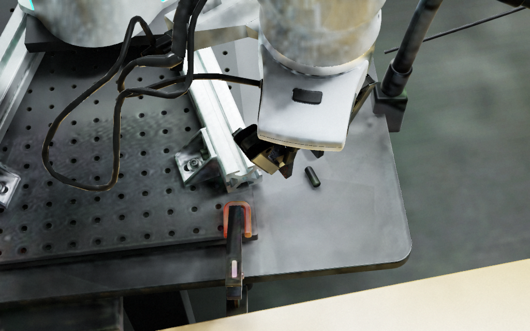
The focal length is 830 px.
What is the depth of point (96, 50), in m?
0.986
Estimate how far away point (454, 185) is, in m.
1.750
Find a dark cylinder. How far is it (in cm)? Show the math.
Position in the image: (311, 173)
Endpoints: (306, 166), (318, 186)
Size in pixels = √((318 - 306)² + (186 - 166)²) = 23 px
Actual size ≈ 2.5 cm
Distance = focal length × actual size / size in pixels = 830 × 2.5 / 23 = 90.2 cm
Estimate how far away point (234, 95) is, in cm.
94.1
